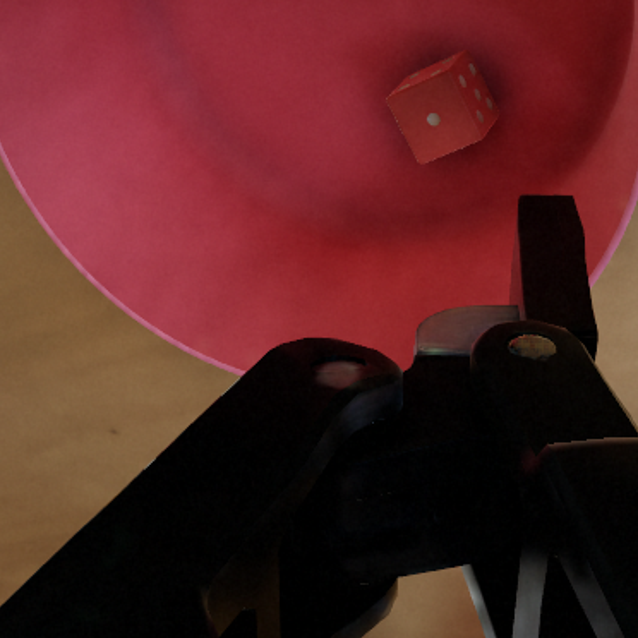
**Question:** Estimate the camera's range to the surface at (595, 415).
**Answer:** About 10.9 cm

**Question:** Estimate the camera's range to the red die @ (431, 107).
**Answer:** About 23.3 cm

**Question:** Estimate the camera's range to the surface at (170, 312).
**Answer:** About 24.3 cm

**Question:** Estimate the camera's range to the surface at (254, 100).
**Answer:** About 26.3 cm

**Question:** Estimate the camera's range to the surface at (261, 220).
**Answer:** About 26.4 cm

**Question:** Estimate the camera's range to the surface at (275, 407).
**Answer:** About 11.1 cm

